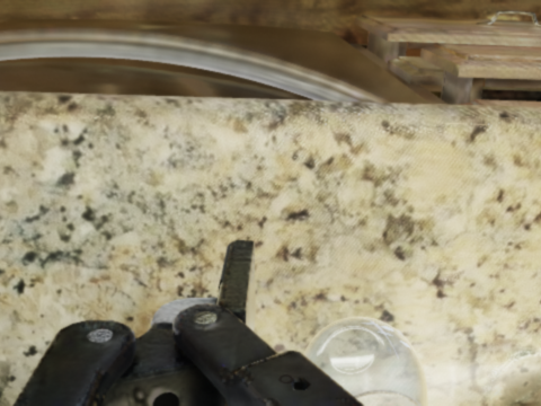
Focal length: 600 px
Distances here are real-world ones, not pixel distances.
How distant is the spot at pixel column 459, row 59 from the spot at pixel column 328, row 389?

22.3in

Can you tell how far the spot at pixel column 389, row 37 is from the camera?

34.3in

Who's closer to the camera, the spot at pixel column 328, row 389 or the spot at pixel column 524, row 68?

the spot at pixel column 328, row 389

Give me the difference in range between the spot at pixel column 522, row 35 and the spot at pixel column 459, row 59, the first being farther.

11.3in

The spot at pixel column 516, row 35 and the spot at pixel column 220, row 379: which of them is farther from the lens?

the spot at pixel column 516, row 35

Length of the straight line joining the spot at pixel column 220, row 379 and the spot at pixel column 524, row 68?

22.3in

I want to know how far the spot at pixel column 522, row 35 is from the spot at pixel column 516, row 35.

0.4in

